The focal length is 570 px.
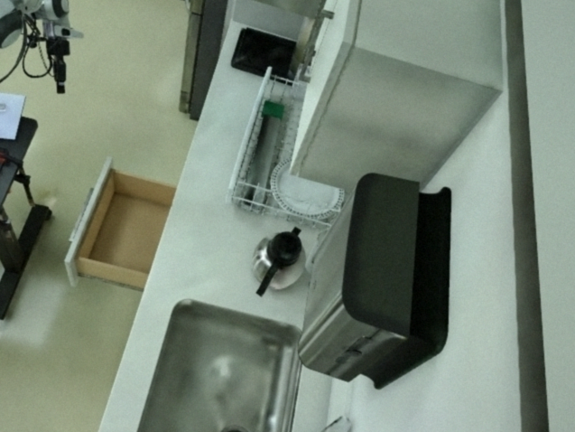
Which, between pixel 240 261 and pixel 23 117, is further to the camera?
pixel 23 117

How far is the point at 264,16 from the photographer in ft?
7.585

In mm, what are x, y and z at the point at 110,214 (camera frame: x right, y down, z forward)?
(-697, -5, 2223)

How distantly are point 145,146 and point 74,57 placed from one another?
27.61 inches

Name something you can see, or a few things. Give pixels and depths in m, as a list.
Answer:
- cabinet door (344, 17): 1.147 m
- dish rack (245, 136): 1.913 m
- carafe (284, 272): 1.712 m

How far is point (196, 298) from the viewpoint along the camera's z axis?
1.737 meters

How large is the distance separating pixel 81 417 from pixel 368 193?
1.703m

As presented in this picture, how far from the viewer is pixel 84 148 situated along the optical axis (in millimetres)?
2870

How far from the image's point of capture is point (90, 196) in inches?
83.76

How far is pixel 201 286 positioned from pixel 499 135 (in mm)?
1026

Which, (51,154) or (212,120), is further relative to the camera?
(51,154)

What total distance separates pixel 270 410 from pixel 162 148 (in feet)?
5.451

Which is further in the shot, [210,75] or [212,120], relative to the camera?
[210,75]

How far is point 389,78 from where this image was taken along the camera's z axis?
1.128m

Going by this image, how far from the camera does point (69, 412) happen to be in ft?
7.424

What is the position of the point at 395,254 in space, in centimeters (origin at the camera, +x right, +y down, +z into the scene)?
(21.5, 7.6, 112.7)

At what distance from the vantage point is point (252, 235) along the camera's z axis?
6.194 ft

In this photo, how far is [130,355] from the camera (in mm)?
1610
